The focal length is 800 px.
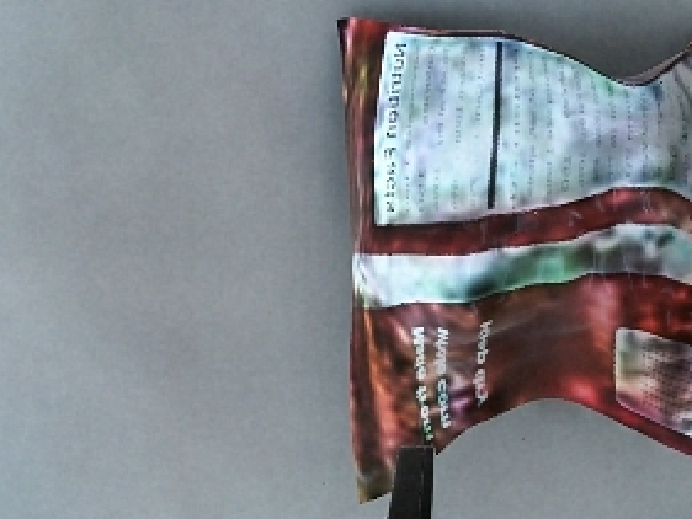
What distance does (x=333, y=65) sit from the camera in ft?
0.721

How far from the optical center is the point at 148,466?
0.937 ft

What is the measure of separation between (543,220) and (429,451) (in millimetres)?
54

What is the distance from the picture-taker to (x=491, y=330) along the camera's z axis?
0.183 metres

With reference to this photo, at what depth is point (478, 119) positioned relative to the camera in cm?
17.5

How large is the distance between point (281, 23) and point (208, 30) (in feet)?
0.070

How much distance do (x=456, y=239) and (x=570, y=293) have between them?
0.092 ft

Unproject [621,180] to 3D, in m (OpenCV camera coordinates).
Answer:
(0.058, -0.017, 0.162)

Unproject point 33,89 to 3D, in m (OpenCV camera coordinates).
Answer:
(-0.096, -0.051, 0.230)

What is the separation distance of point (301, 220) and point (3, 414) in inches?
5.64

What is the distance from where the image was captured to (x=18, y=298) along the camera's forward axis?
261 mm

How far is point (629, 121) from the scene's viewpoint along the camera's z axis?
0.530 ft

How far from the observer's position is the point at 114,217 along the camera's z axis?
245 millimetres

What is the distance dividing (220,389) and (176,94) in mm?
101

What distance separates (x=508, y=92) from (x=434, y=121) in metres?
0.018

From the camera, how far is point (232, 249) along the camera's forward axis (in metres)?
0.246

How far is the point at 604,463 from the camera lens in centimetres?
26.9

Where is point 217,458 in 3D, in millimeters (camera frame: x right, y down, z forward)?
(-47, 71, 281)
